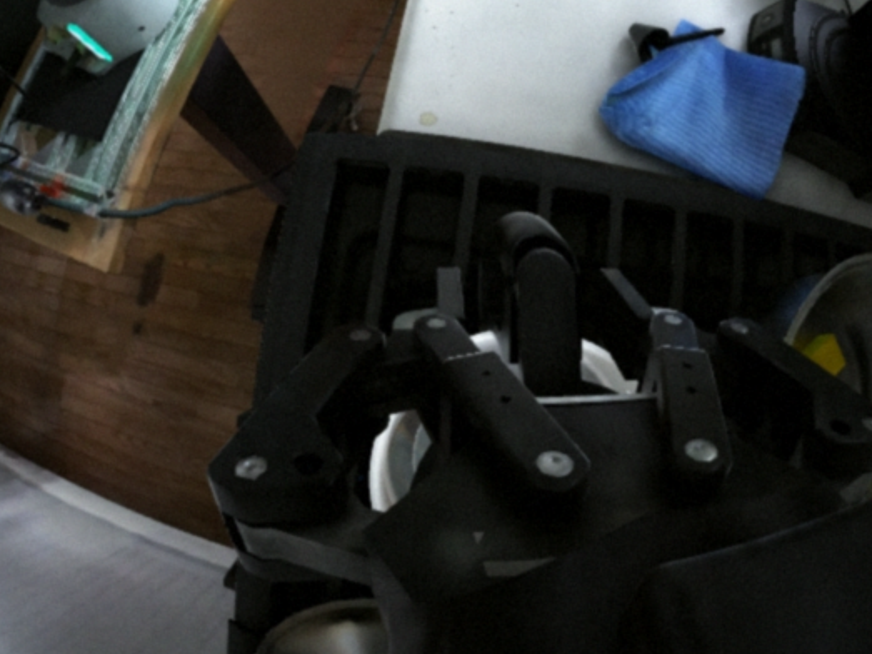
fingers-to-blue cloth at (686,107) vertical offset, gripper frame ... Up: 6 cm
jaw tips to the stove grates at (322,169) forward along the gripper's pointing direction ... 18 cm
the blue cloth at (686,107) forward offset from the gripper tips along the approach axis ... 24 cm
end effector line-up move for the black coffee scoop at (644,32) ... Right: 14 cm and up: 12 cm
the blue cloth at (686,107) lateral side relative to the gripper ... Right
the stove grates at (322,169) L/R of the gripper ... Left
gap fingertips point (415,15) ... 32 cm
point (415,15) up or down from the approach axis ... Up
